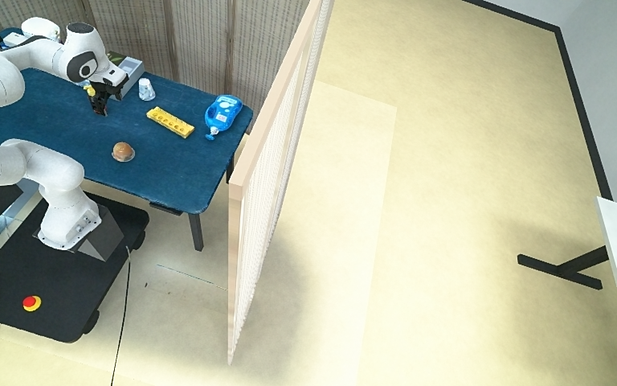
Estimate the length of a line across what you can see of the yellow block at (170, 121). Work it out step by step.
True size ≈ 23.0 cm
Edges: (150, 110), (190, 133)
Size in the image = √((190 − 150)² + (133 − 110)²) = 46 px
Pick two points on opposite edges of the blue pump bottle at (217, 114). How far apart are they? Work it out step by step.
True size ≈ 14.6 cm
Edges: (209, 107), (230, 125)
Size in the image = √((230 − 209)² + (125 − 107)²) = 28 px
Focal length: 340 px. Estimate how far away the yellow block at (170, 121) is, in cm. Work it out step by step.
Depth = focal length × true size / size in the image = 340 × 23.0 / 46 = 170.0 cm
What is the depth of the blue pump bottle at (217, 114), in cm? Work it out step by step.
Depth = focal length × true size / size in the image = 340 × 14.6 / 28 = 177.3 cm
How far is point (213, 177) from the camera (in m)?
1.594
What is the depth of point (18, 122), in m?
1.543
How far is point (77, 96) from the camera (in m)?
1.679
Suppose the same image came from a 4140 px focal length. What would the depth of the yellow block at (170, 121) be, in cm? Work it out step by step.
Depth = focal length × true size / size in the image = 4140 × 23.0 / 46 = 2070.0 cm
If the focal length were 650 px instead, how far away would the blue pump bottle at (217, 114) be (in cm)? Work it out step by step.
Depth = focal length × true size / size in the image = 650 × 14.6 / 28 = 338.9 cm
